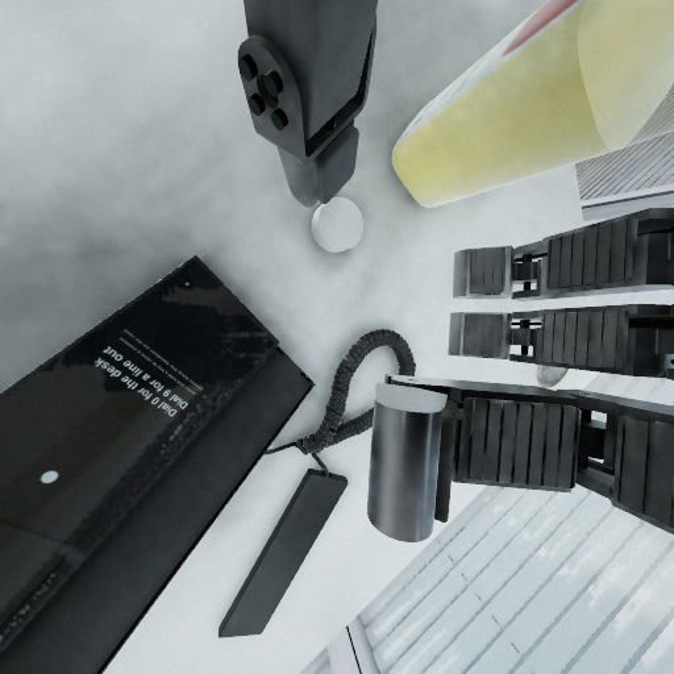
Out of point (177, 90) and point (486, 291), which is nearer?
point (486, 291)

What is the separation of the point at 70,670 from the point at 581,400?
0.786 feet

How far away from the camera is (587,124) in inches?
3.97

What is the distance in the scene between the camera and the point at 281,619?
28.2 cm

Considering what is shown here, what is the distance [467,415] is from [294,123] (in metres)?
0.084

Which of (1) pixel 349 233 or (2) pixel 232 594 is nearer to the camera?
(1) pixel 349 233

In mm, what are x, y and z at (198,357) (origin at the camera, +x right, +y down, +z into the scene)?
(-79, 12, 144)

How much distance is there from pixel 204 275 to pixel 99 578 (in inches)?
6.31

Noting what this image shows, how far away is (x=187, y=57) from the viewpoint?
5.58 inches

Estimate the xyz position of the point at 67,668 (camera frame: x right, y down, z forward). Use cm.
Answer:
(-12.4, 15.2, 11.6)

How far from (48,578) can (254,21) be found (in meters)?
0.205

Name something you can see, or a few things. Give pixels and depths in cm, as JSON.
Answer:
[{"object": "telephone handset", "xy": [278, 561], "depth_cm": 24.7}, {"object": "telephone cord", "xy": [332, 425], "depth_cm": 21.4}]

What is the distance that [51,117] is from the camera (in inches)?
5.12

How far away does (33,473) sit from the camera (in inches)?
4.16

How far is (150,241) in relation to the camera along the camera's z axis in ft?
0.515

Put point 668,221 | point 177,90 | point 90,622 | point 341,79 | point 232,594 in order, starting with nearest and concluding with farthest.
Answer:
point 341,79 → point 668,221 → point 90,622 → point 177,90 → point 232,594

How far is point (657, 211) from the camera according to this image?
8.1cm

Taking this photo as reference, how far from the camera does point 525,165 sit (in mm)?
129
